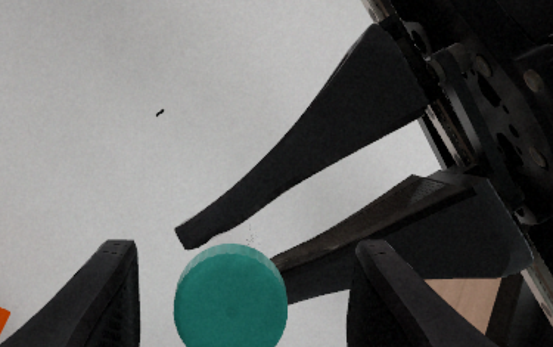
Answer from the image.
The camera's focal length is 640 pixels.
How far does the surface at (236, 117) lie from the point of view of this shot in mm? 482
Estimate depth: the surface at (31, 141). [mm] 385
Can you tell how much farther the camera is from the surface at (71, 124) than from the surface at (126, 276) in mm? 300
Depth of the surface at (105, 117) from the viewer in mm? 418
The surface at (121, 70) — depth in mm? 436
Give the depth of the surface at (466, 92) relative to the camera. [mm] 149
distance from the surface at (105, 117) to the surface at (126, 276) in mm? 332
